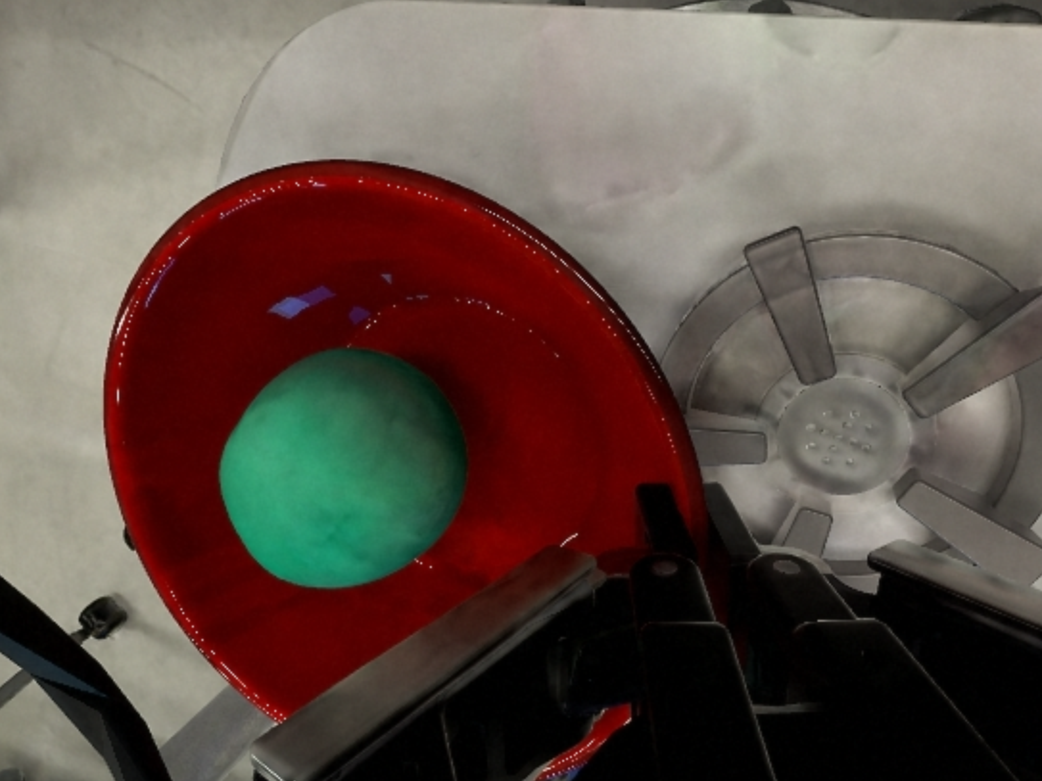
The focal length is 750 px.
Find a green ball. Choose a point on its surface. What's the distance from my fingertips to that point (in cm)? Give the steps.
Where the fingertips would meet: at (675, 522), depth ≈ 17.1 cm
Green ball: at (321, 444), depth ≈ 17.2 cm
Forward = object depth - fingertip depth = 17.2 - 17.1 = 0.1 cm
Right of the fingertips ≈ -8.1 cm
Down from the fingertips ≈ -1.8 cm
Distance = √(forward² + right² + down²) = √(0.1² + (-8.1)² + (-1.8)²) = 8.3 cm
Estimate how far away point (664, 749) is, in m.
0.081
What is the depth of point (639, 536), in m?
0.161
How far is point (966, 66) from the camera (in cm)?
21.4
